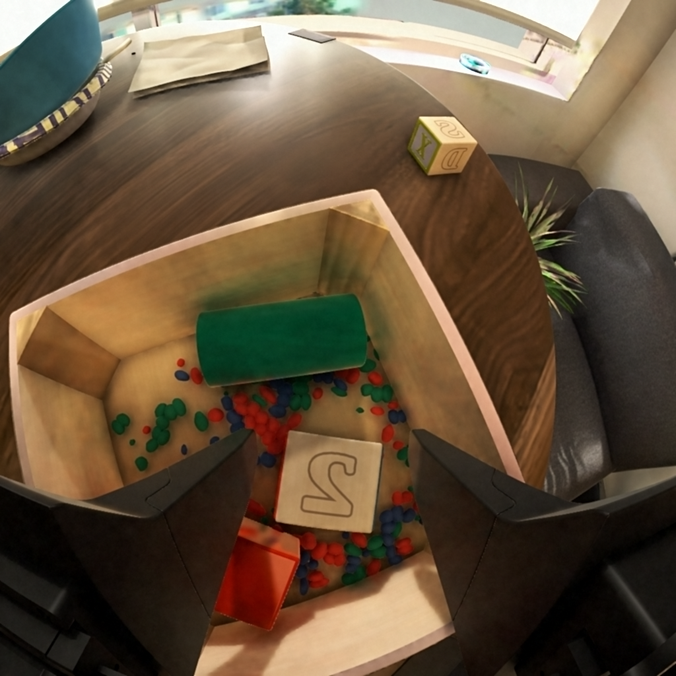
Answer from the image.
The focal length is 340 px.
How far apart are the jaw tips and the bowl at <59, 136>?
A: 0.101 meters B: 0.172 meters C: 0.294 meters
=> C
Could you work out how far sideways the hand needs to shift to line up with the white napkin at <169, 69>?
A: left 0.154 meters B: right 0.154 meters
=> A
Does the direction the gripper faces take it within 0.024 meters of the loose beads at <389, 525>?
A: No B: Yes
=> A
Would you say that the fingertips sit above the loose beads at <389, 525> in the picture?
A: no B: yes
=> B
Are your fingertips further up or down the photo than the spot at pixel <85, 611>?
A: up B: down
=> A
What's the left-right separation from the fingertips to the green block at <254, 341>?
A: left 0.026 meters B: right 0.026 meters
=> A
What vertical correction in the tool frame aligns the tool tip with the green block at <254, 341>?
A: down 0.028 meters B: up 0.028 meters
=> B
